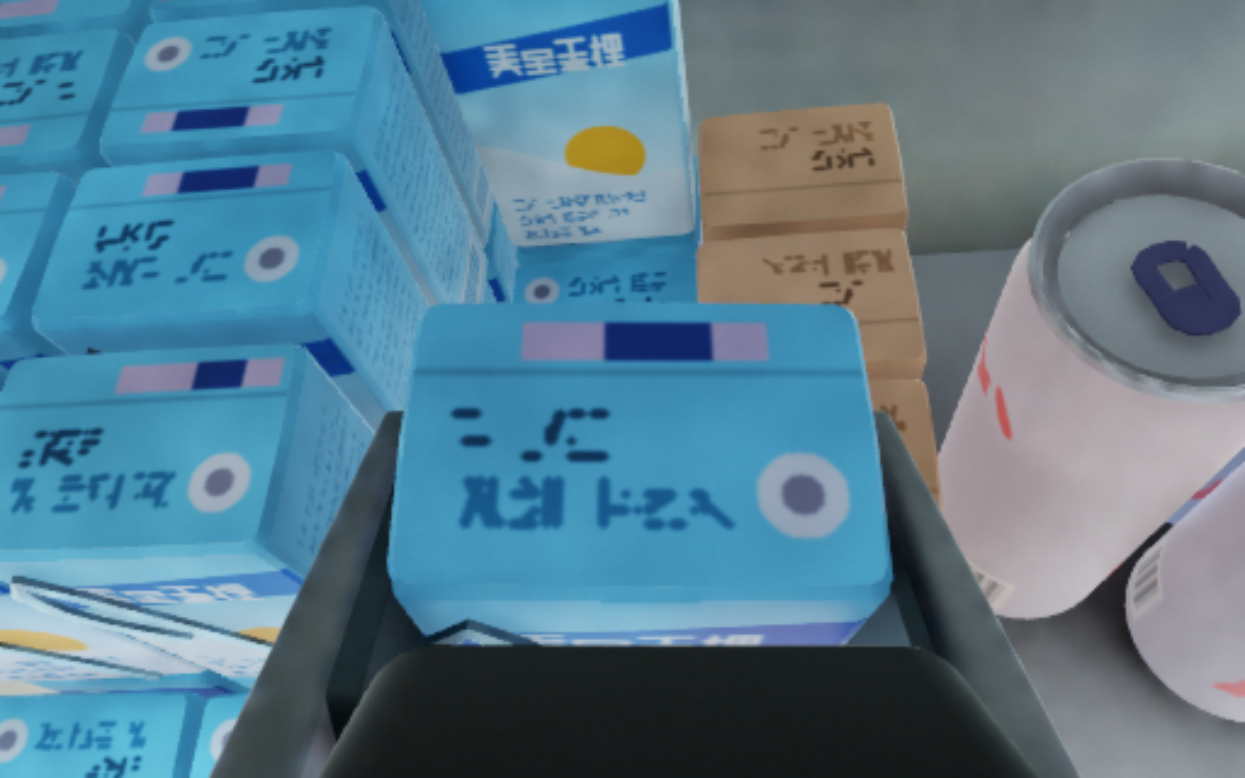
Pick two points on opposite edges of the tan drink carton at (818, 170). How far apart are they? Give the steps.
Actual size ≈ 5.0 cm
Endpoints: (698, 178), (901, 165)
Apparent size = √((901 − 698)² + (178 − 165)²) = 203 px
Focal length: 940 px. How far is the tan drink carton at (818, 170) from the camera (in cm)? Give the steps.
Depth = focal length × actual size ÷ apparent size = 940 × 5.0 ÷ 203 = 23.2 cm
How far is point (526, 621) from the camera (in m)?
0.101
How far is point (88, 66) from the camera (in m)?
0.188
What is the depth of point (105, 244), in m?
0.165
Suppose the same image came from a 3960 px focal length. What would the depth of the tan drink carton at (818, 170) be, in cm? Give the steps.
Depth = focal length × actual size ÷ apparent size = 3960 × 5.0 ÷ 203 = 97.5 cm
